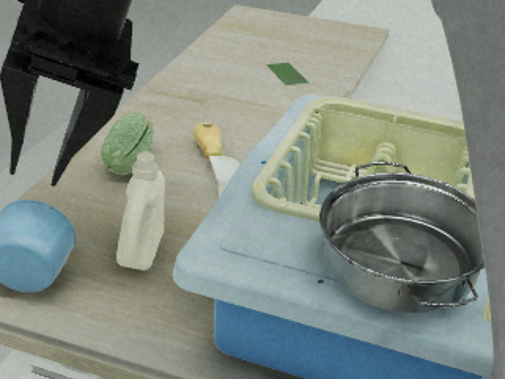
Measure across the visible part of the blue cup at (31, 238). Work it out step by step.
Real size ≈ 6.6 cm
Edge pixels: (4, 286), (50, 206)
Size in the image = √((50 − 4)² + (286 − 206)²) = 92 px
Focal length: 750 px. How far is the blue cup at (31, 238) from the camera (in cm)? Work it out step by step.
Distance from the camera = focal length × real size ÷ size in the image = 750 × 6.6 ÷ 92 = 53.8 cm
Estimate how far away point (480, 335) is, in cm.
39.6
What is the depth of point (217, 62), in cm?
92.6
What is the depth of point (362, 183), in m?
0.46
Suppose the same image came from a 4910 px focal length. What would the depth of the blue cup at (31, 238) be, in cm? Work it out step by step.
Distance from the camera = focal length × real size ÷ size in the image = 4910 × 6.6 ÷ 92 = 352.2 cm
